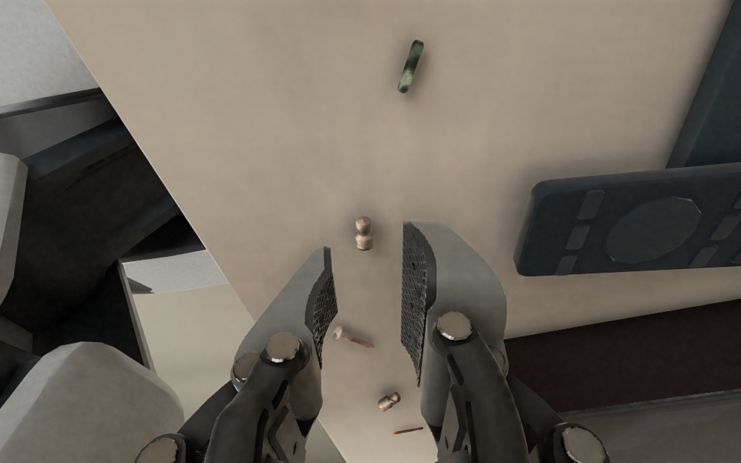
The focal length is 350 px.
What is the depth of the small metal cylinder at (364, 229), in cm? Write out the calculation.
Real span ~ 1.5 cm
Edge pixels: (364, 216), (364, 251)
Span in pixels = 251 - 216 = 35 px
Distance from the camera = focal length * real span / span in pixels = 350 * 1.5 / 35 = 15.0 cm
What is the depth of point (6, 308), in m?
0.451
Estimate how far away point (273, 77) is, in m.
0.106
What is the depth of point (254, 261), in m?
0.158
